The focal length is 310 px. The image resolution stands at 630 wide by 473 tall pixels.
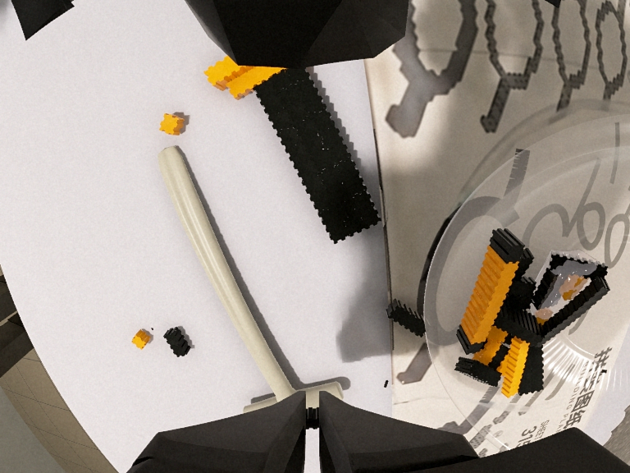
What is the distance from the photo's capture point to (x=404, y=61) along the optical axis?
0.318 feet

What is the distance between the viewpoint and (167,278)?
12.5cm

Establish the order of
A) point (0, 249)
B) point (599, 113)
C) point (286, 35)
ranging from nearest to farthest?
point (286, 35), point (599, 113), point (0, 249)

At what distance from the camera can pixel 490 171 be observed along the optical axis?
10.7 centimetres

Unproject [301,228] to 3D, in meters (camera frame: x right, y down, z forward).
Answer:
(-0.005, -0.003, 0.117)

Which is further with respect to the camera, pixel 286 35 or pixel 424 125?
pixel 424 125

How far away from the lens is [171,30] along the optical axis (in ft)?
0.312

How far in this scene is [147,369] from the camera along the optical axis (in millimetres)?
141

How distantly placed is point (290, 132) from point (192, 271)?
0.228 ft

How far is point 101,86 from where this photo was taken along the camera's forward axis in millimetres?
101

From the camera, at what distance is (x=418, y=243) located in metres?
0.116

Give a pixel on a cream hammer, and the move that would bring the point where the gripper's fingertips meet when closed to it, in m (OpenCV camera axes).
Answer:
(197, 231), offset (-0.044, -0.065, 0.008)

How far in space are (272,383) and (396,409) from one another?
0.068 meters

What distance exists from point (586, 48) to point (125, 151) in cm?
21.6

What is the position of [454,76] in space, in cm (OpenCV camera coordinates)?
(5.2, -6.0, 9.8)

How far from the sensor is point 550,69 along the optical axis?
93 millimetres

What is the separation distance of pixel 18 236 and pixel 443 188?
0.221 m

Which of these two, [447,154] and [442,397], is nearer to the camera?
[447,154]
